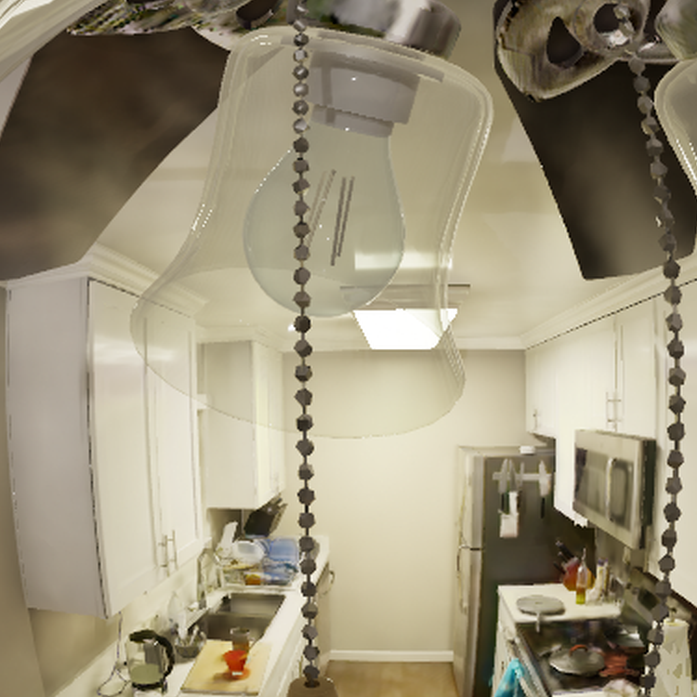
The spot at (x=69, y=580) has a depth from the camera of 54.2 in.
From the lens, the spot at (x=673, y=184) is about 16.2 in away.
The camera is separated from the spot at (x=166, y=177) by 41.2 in.
From the lens, the spot at (x=214, y=12) is about 8.6 in away.
Of the spot at (x=162, y=564) and the spot at (x=28, y=517), the more remote from the camera is the spot at (x=162, y=564).
The estimated depth of the spot at (x=407, y=19) from the camera is 5.2 in.
Going straight from the spot at (x=28, y=517) to the spot at (x=673, y=184) covers 67.1 in.
